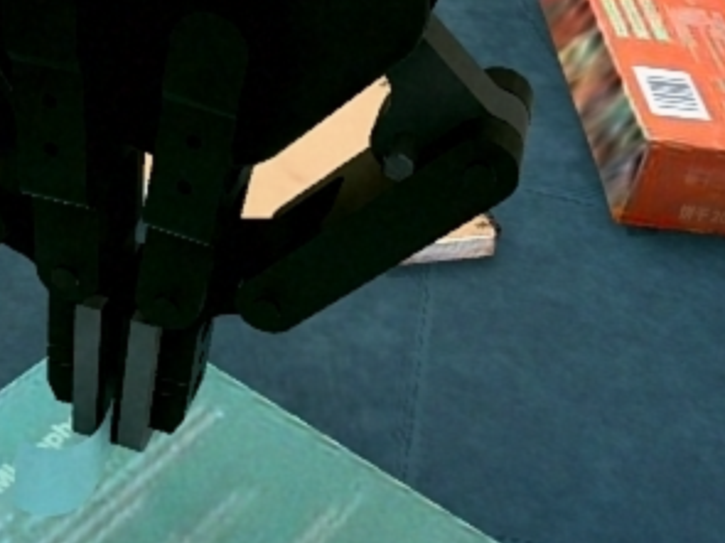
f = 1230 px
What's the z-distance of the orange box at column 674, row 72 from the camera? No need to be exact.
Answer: 63 cm
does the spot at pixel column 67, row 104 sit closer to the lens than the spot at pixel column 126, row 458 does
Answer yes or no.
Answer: Yes
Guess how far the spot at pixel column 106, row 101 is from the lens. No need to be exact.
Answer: 20 cm
